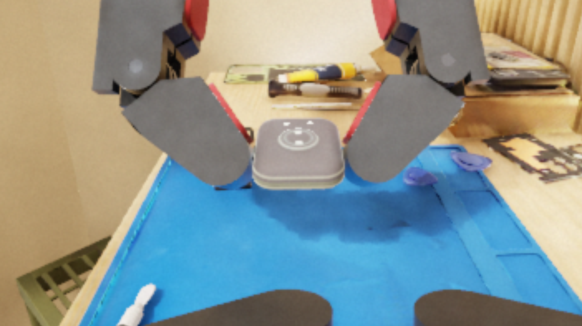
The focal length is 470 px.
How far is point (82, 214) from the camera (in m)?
0.757
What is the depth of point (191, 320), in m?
0.118
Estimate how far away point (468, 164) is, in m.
0.340
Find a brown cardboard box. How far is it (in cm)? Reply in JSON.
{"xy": [509, 115], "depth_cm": 38.9}
